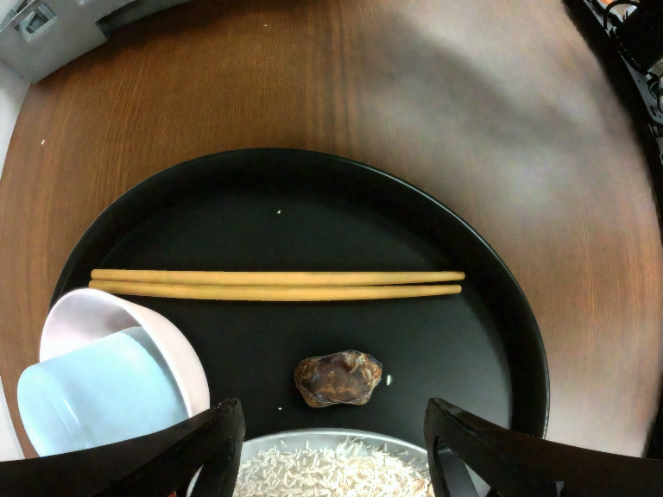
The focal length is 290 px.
What is the distance between the camera and point (244, 443)? 0.123 m
Camera-to-wooden chopstick @ (205, 293) range? 0.149 m
Is the separation between point (202, 15) and the camera under 0.4 m? yes
Which has the lower depth value, point (617, 173) or point (201, 168)? point (201, 168)
What's the camera depth reading for point (393, 199)? 0.148 m
